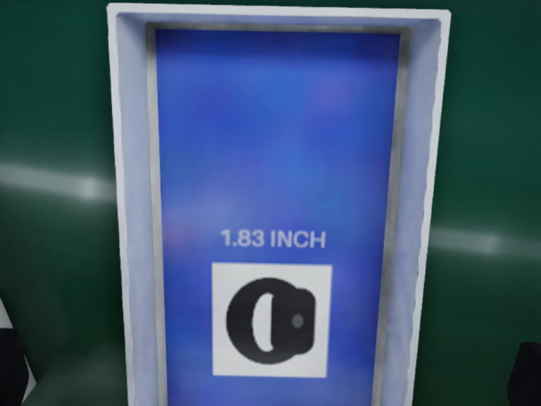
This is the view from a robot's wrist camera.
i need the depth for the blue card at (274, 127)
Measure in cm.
The camera is 13.6 cm from the blue card at (274, 127).
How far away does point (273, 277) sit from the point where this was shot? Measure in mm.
It's about 146 mm away.
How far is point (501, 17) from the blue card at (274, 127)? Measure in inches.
Close to 2.5 in.
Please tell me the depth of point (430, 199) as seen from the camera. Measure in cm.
Roughly 11.6 cm.
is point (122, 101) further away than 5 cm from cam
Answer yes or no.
yes
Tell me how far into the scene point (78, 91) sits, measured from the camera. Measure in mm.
Roughly 138 mm.
